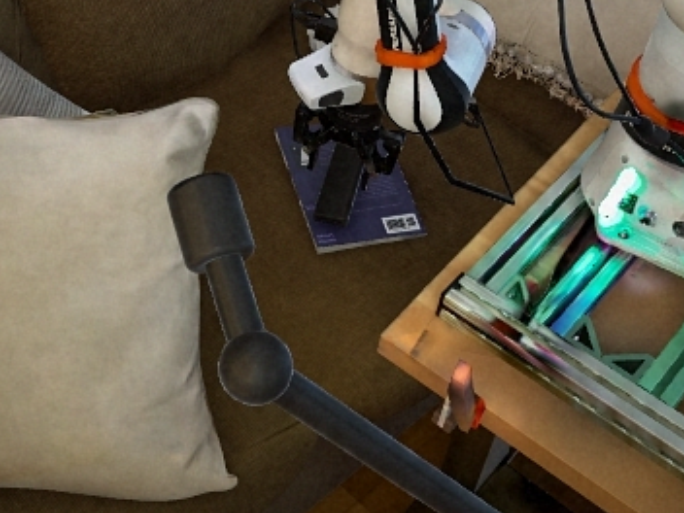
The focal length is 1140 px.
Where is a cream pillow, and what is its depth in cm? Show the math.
Position in the image: (34, 273)
Opposite edges: (7, 114), (24, 487)
Size in the image = sqrt((24 - 7)^2 + (487 - 114)^2) = 373 px
True size: about 39.9 cm
Distance = focal length * true size / size in the image = 1140 * 39.9 / 373 = 121.9 cm
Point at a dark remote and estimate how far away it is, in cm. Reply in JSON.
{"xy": [342, 175], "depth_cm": 157.5}
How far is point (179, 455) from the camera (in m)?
1.247
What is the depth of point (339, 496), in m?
1.812
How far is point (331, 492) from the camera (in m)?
1.816
